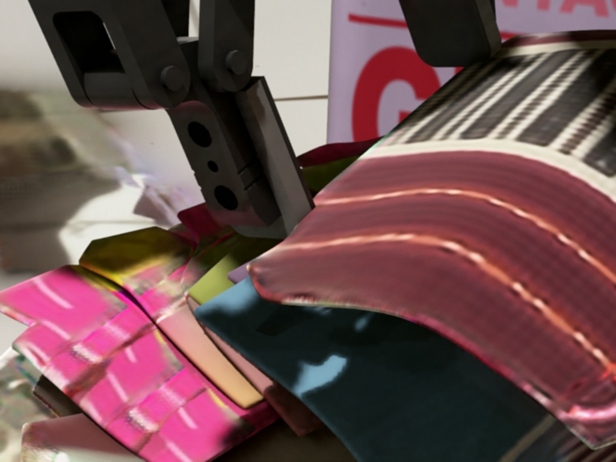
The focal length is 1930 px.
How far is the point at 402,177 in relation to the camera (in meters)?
0.418

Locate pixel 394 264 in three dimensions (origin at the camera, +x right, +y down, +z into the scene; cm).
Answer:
(1.7, 0.7, 38.3)

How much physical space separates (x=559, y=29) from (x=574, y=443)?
33.9 centimetres

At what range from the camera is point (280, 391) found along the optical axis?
0.490m

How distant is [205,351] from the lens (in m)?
0.503

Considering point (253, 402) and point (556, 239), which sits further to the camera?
point (253, 402)

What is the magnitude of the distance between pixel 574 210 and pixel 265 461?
0.124 meters

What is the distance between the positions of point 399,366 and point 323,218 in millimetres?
47

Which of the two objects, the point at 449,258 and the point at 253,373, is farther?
the point at 253,373

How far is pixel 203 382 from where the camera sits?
498 mm

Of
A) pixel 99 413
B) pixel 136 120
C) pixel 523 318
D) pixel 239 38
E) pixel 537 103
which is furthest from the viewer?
pixel 136 120

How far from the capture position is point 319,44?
46.32 inches

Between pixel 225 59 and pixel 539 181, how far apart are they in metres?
0.070

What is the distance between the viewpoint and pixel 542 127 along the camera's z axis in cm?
41.8

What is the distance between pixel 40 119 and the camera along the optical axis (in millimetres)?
1081

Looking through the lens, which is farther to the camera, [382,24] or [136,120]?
[136,120]

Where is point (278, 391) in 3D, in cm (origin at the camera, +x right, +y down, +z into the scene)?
(-0.7, 4.1, 49.0)

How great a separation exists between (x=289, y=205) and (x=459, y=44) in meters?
0.079

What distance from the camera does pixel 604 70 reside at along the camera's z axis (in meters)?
0.438

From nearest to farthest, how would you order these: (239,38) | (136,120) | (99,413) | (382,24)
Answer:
(239,38)
(99,413)
(382,24)
(136,120)

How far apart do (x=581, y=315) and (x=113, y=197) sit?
2.128 feet

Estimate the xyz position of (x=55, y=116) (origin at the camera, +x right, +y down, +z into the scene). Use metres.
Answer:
(-0.142, -0.064, 1.084)

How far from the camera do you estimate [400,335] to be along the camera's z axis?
452mm
